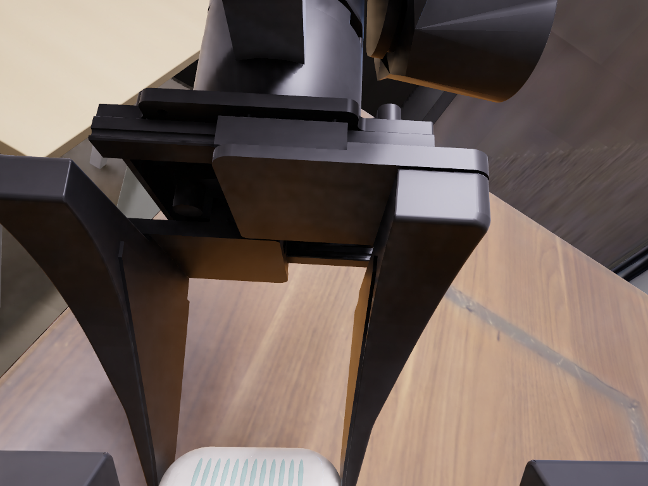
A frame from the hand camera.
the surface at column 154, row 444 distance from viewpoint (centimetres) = 15.3
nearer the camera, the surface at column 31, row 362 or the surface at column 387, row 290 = surface at column 387, row 290
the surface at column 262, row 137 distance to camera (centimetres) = 10.6
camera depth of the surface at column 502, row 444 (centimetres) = 36.1
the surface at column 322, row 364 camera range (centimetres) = 33.2
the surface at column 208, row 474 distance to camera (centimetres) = 15.3
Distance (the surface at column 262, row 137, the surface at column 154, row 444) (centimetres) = 10.6
